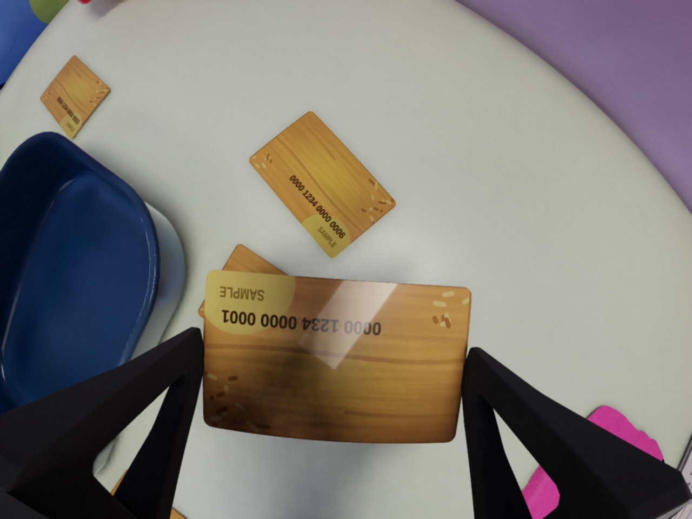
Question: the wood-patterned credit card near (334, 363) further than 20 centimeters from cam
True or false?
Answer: false

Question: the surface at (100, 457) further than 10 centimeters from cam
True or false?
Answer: true

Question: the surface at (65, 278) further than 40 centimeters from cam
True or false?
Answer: false

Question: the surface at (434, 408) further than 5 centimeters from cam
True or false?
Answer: true

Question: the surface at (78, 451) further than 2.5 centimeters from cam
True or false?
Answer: true

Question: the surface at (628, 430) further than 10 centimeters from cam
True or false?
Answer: true

